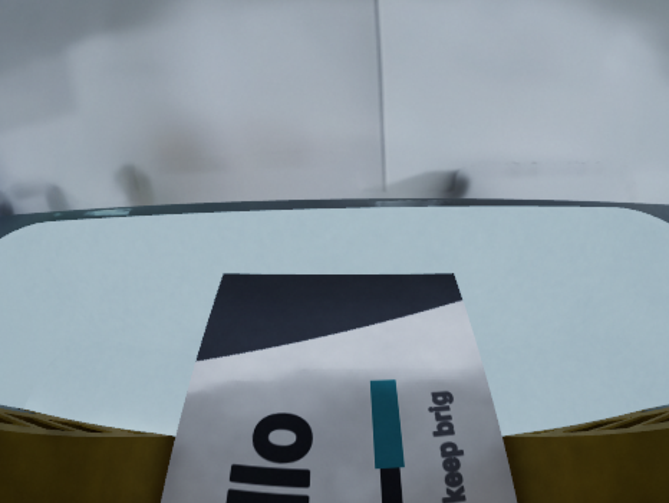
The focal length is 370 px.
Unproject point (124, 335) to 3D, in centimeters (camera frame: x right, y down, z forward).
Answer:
(-9.7, 4.0, 14.8)

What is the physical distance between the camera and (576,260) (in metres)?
0.129

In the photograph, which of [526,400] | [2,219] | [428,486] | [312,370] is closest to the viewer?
[428,486]

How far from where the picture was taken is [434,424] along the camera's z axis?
0.241ft

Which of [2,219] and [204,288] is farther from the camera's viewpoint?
[2,219]

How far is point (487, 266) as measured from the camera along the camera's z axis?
0.130m

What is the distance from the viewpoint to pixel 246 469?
0.066 m

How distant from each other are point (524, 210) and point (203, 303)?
0.129m

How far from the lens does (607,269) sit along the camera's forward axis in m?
0.130

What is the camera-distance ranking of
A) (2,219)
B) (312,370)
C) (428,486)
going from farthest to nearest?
(2,219)
(312,370)
(428,486)

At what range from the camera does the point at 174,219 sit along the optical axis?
12.7cm

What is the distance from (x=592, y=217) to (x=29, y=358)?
0.260 metres

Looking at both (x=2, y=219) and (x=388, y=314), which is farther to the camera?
(x=2, y=219)

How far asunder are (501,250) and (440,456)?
3.32 inches

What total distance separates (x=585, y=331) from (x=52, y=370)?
258mm

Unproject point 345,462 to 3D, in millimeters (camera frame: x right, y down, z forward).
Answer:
(2, 44, 68)

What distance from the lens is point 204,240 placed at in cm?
12.7

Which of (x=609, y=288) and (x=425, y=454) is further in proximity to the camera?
(x=609, y=288)

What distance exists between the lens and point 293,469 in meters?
0.066

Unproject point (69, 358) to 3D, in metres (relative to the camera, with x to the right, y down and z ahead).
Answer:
(-0.131, 0.054, 0.144)

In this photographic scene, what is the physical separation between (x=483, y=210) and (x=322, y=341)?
0.075 meters

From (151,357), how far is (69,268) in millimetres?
55

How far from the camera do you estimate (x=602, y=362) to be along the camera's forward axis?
0.132 m
